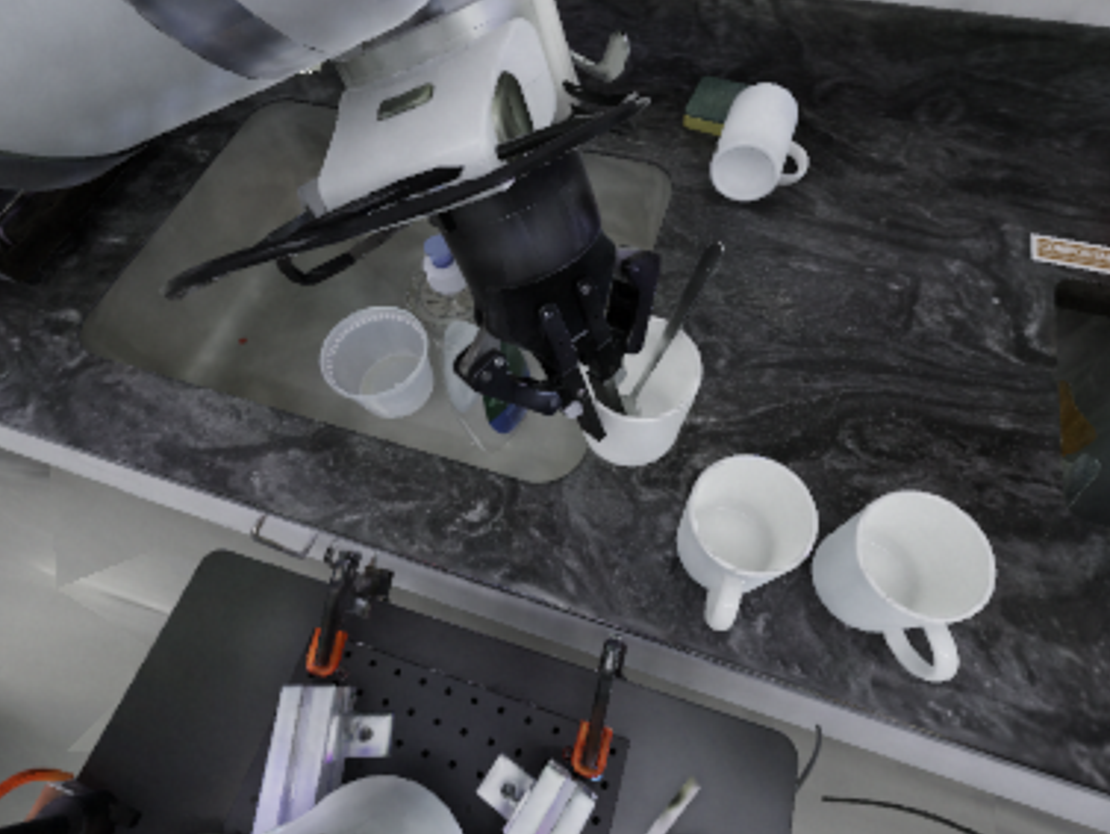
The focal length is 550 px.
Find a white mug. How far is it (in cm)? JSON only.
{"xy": [743, 163], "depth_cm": 52.9}
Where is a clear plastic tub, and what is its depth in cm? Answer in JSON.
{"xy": [378, 337], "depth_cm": 65.2}
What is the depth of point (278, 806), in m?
0.421
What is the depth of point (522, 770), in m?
0.454
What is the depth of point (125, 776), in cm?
48.6
